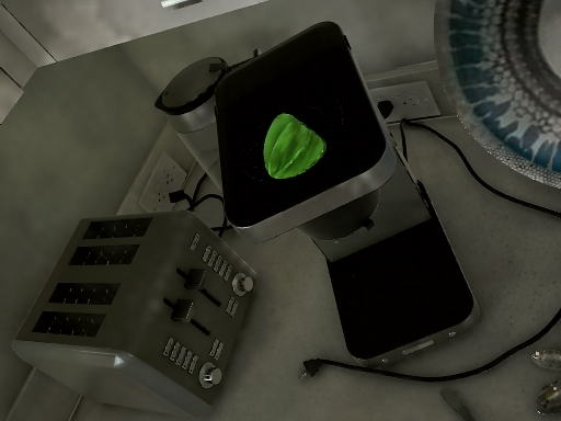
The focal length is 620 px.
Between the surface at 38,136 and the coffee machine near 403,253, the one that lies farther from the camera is the surface at 38,136.
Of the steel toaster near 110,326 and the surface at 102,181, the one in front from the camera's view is the steel toaster near 110,326.
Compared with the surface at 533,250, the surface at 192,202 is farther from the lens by 38.1 centimetres.
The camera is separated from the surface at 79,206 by 107.7 centimetres.
